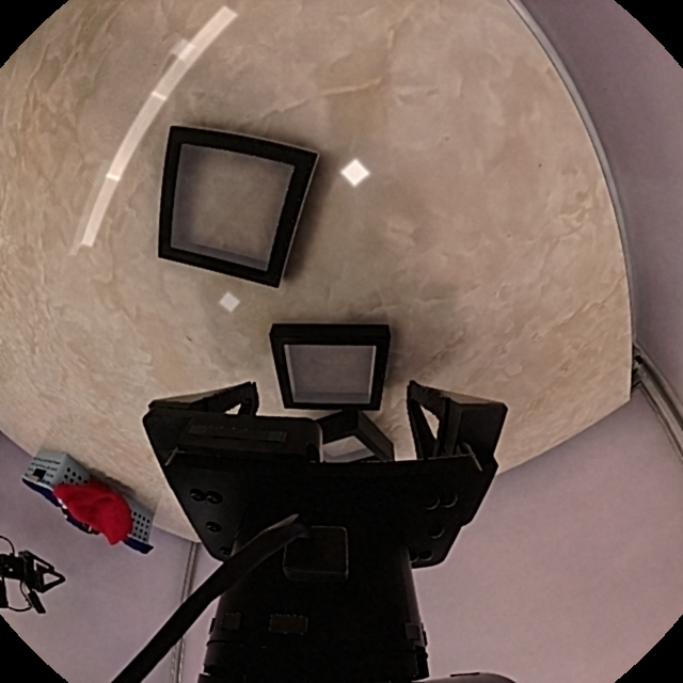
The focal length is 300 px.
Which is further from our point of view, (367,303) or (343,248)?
(367,303)

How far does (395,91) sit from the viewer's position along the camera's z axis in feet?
0.316

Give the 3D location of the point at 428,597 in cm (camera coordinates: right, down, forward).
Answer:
(12.3, 36.2, 30.6)

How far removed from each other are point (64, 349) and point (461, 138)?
1.121 feet

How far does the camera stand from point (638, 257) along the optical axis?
0.602ft

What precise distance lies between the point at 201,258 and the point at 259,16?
124mm

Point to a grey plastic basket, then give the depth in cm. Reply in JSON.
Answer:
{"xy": [64, 465], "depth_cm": 35.2}

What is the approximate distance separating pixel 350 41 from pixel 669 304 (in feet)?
1.081

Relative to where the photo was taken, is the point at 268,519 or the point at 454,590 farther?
the point at 454,590

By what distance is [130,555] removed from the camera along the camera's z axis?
59.8 centimetres

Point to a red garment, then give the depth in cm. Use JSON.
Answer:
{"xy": [108, 509], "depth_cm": 36.2}

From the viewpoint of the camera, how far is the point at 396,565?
0.062m

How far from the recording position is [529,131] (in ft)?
0.329

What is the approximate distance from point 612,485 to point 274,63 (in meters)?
0.484

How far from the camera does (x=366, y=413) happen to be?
0.234m

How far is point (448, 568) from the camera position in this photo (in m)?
0.320

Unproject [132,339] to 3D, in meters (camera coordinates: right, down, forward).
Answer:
(-0.156, -0.001, 0.188)

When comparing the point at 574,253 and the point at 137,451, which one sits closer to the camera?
the point at 574,253

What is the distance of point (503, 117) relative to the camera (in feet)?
0.323
